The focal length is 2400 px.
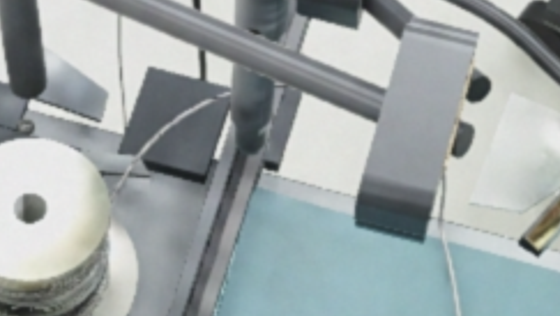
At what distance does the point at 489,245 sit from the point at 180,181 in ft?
0.498

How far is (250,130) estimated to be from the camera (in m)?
1.106

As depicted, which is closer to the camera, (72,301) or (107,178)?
(72,301)

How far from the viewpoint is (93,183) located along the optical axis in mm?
1081

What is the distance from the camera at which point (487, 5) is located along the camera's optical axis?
92.3 cm

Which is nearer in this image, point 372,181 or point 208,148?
point 372,181

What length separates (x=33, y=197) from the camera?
3.544 ft

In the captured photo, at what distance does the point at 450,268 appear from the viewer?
1142 mm

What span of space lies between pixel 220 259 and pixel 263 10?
6.15 inches

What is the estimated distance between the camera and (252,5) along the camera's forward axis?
101.0 cm

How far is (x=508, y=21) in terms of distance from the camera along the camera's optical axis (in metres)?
0.918

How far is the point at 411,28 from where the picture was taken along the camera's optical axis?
86.5 cm

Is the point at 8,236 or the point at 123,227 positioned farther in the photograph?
the point at 123,227

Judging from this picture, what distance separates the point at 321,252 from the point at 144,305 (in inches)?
3.50

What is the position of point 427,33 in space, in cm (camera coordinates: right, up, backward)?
(5.3, 4.5, -86.5)

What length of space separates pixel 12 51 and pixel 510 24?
0.853ft

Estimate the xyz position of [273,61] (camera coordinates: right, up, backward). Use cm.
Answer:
(-0.3, 3.8, -93.3)
